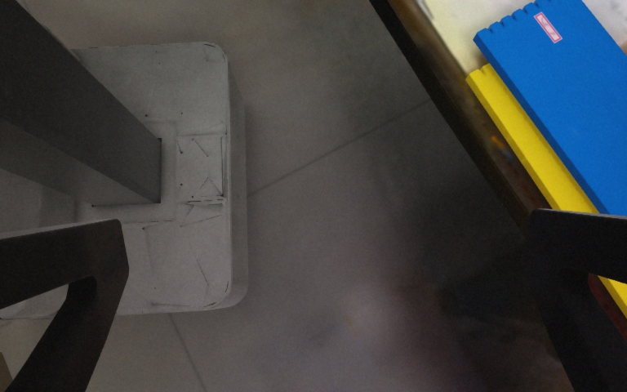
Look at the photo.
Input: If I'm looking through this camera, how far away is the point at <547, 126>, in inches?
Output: 11
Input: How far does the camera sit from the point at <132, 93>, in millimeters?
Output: 847
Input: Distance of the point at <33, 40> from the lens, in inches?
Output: 18
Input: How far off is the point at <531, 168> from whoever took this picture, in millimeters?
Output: 300
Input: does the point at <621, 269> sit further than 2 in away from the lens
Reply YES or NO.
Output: YES.
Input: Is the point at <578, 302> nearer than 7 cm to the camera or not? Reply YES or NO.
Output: NO.
